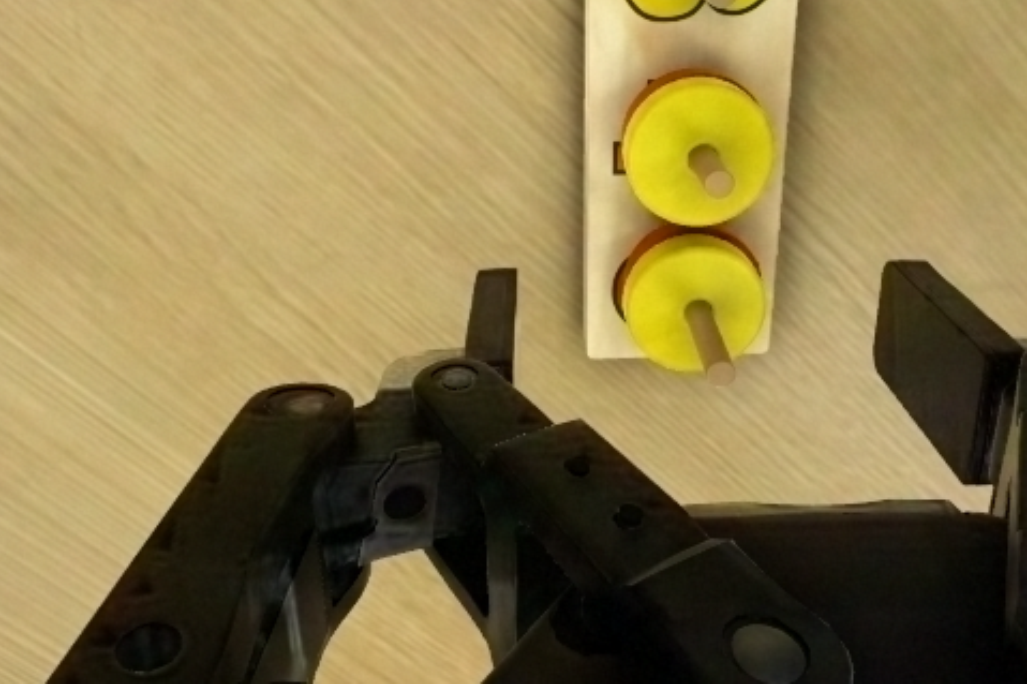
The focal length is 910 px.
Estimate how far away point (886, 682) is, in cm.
7.4
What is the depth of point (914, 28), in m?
0.25
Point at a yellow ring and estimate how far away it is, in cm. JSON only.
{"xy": [727, 106], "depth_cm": 21.9}
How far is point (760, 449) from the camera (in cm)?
29.4
